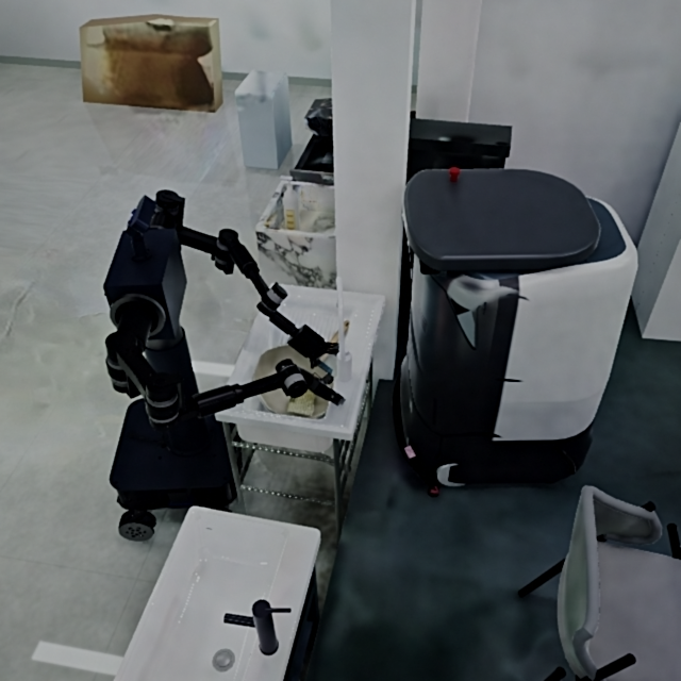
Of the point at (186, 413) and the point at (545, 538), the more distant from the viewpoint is the point at (545, 538).
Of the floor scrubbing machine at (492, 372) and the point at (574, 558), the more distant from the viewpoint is the floor scrubbing machine at (492, 372).
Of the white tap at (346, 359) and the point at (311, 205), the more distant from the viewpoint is the point at (311, 205).
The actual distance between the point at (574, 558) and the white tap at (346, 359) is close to 0.9 m.
